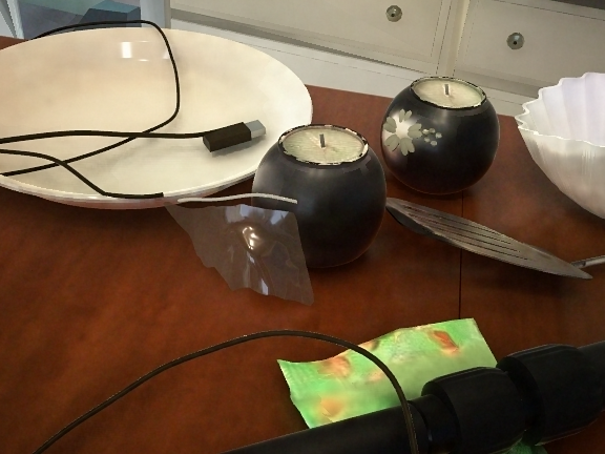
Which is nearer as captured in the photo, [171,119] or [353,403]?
[353,403]

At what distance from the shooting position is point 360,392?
0.888 feet

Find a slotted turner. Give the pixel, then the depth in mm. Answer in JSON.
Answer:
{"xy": [450, 232], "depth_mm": 338}

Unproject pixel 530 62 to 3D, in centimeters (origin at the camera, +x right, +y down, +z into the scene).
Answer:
(47.2, -34.0, 145.0)

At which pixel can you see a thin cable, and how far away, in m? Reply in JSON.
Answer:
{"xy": [149, 376], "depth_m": 0.257}

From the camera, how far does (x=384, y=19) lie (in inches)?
59.33

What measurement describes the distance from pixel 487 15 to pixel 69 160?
1.237m

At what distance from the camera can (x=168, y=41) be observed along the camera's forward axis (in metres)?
0.499

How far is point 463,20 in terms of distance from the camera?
1463 millimetres

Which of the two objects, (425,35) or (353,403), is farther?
(425,35)

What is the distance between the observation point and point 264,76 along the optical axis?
0.470m

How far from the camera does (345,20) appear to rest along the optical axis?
1.539 m

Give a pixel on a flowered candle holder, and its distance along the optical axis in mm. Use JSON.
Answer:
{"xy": [442, 139], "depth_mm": 379}

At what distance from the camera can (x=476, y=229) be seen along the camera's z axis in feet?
1.177

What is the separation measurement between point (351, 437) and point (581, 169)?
22.3 centimetres

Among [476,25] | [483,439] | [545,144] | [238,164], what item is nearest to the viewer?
[483,439]

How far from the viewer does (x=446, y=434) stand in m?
0.235

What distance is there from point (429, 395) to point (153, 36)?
1.170 ft

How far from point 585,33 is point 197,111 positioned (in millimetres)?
1155

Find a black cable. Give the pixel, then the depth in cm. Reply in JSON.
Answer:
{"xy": [246, 135], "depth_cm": 41.8}

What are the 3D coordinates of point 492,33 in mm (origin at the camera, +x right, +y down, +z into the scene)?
(391, -401, 1445)
